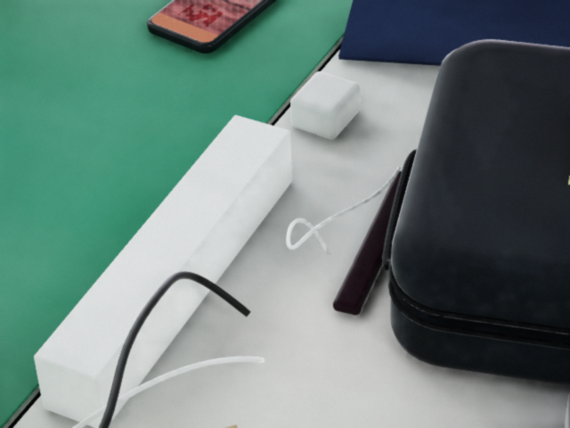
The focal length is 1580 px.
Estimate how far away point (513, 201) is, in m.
1.005
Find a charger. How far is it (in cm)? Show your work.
Position in the image: (321, 108)
Edge pixels: (294, 94), (355, 114)
Size in the image = √((355 − 294)² + (114 − 94)²) = 64 px
True size ≈ 5.1 cm
Depth = focal length × true size / size in the image = 1580 × 5.1 / 64 = 125.9 cm
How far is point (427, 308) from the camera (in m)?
0.985
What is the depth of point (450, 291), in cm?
96.9
